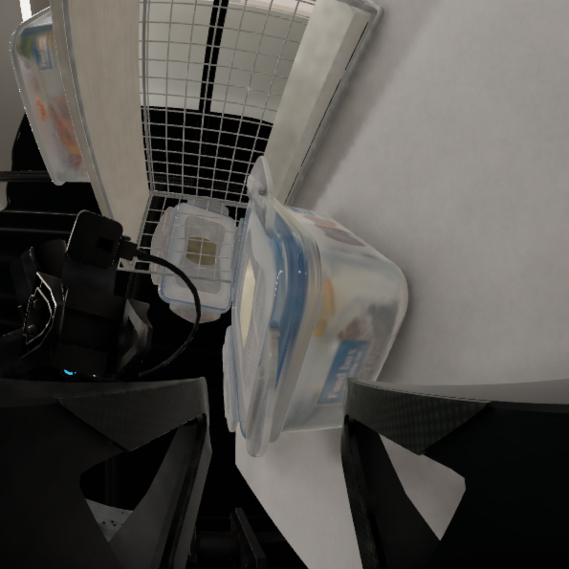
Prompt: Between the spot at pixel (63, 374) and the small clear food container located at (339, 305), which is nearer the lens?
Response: small clear food container located at (339, 305)

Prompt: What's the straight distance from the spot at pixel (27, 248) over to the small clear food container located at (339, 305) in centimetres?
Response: 181.9

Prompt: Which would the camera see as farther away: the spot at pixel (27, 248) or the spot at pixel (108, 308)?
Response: spot at pixel (27, 248)

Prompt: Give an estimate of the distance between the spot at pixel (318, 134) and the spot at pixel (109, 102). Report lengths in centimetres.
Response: 20.0

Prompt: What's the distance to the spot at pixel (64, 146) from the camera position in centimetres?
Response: 21.1

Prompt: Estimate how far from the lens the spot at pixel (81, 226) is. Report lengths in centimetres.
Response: 19.7

